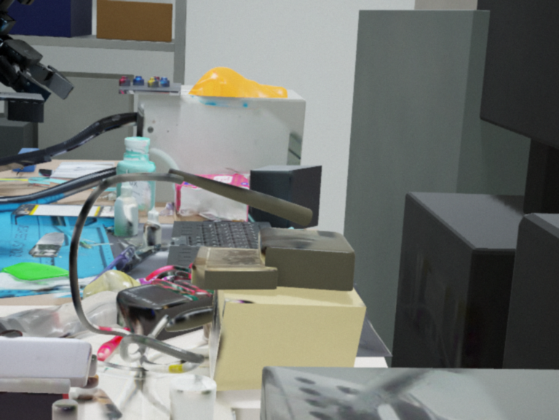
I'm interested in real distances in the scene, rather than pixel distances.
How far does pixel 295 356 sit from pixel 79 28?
2.189 meters

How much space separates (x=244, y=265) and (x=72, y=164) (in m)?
0.940

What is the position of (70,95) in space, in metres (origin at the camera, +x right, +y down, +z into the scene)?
(-0.635, -0.347, 2.704)

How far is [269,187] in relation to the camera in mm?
1289

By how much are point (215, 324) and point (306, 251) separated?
0.104 m

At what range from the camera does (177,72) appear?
2614 mm

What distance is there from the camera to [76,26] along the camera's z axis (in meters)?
2.682

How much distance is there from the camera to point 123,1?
262.7cm

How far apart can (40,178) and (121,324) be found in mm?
709

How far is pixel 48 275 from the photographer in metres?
1.000

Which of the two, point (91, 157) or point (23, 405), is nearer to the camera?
point (23, 405)

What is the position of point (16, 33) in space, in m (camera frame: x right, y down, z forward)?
(-0.768, -0.513, 2.593)

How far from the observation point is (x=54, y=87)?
1.431m

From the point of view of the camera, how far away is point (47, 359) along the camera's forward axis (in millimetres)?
676

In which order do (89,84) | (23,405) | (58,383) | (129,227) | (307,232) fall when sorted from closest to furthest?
(58,383) < (23,405) < (307,232) < (129,227) < (89,84)

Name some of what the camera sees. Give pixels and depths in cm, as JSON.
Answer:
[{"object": "pale yellow box", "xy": [279, 282], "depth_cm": 75.3}, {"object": "open phone", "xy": [54, 215], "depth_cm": 125.9}]

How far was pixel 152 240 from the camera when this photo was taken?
116.2 centimetres

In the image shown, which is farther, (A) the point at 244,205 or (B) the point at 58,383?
(A) the point at 244,205
